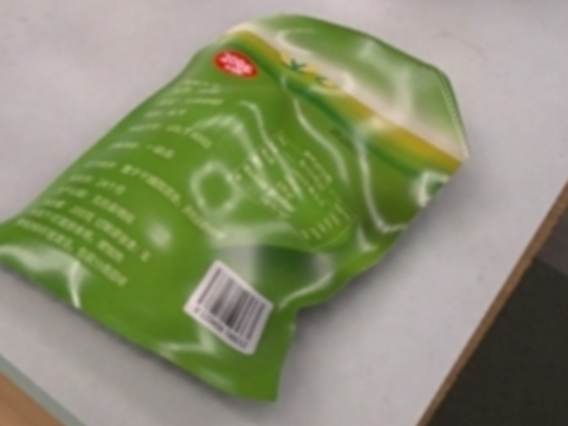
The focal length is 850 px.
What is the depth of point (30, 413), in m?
0.359
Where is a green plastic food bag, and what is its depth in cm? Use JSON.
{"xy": [206, 239], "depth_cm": 36.4}
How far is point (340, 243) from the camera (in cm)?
38.7
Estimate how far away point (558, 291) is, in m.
1.174
